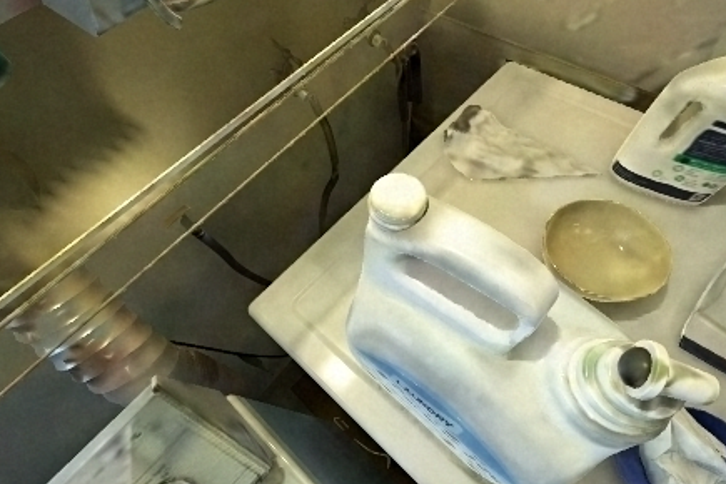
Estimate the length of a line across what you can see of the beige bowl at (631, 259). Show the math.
Real span: about 14.8 cm
Edges: (542, 250), (670, 250)
Span in pixels = 670 - 542 = 128 px
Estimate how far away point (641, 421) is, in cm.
18.3
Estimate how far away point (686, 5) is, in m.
0.525
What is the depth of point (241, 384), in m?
0.764
